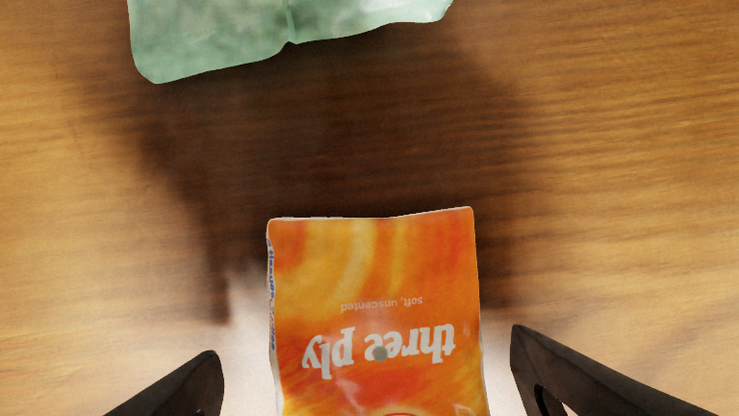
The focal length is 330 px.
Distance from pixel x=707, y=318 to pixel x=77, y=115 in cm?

22.1

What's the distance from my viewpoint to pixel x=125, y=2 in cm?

10.2

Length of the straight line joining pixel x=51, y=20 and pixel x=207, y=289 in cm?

9.6

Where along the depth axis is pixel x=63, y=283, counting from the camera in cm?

10.6

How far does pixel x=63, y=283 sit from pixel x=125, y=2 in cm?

9.1

